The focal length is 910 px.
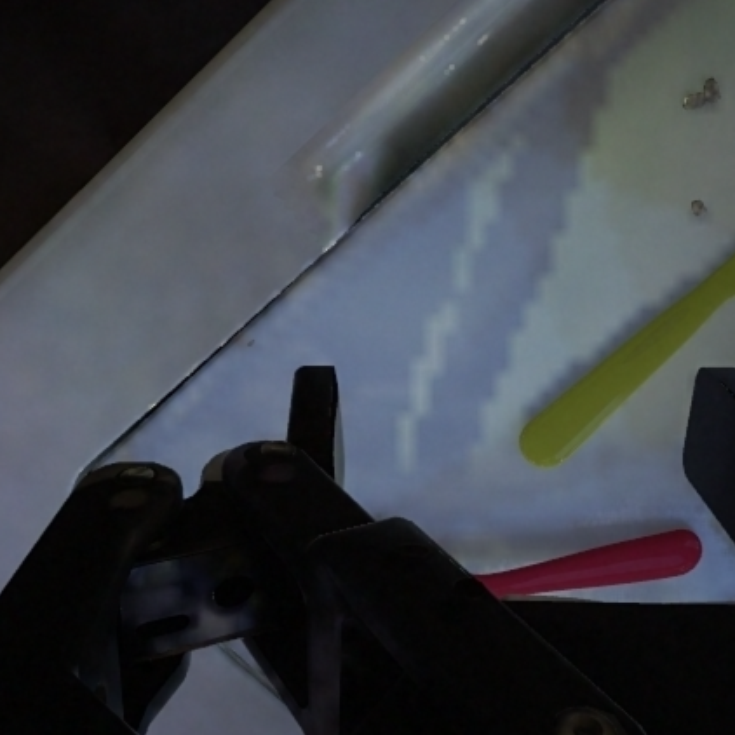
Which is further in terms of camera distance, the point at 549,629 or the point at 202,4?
the point at 202,4

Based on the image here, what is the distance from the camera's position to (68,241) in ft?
1.146

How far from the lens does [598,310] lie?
0.361m

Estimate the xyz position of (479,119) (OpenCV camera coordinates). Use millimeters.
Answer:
(42, -93, 341)

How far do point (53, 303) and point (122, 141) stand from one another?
3.029 ft

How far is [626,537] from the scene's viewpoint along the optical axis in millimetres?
396

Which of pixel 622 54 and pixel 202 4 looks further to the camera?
pixel 202 4

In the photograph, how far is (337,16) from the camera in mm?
325

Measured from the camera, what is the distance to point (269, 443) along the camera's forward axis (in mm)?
122

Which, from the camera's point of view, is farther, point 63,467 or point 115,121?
point 115,121

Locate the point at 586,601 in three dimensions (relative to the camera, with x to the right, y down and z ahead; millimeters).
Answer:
(24, 26, 101)

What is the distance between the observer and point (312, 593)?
0.331 feet

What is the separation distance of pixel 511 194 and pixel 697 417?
0.198 metres

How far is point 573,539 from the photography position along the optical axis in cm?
39.5

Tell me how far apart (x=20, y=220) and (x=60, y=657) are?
126.1 centimetres

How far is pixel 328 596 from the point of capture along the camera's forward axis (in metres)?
0.098

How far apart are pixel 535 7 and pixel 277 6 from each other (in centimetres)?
9.6
